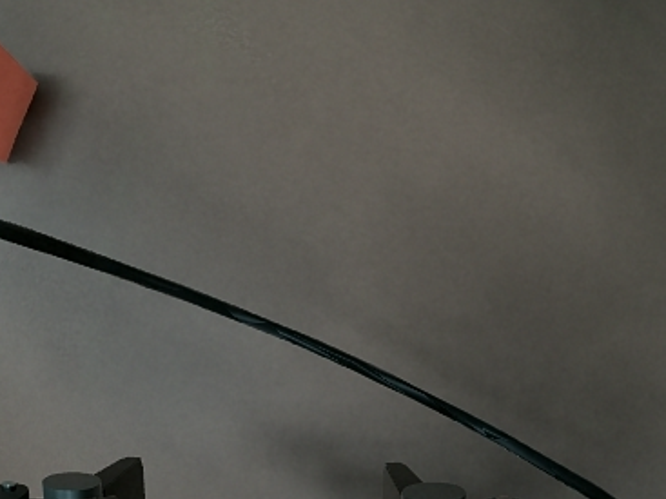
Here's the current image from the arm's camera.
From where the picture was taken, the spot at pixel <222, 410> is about 27.4 centimeters away.
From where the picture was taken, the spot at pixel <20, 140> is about 29.4 centimeters away.
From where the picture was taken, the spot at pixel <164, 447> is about 26.9 centimeters away.
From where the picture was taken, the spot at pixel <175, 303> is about 28.2 centimeters away.
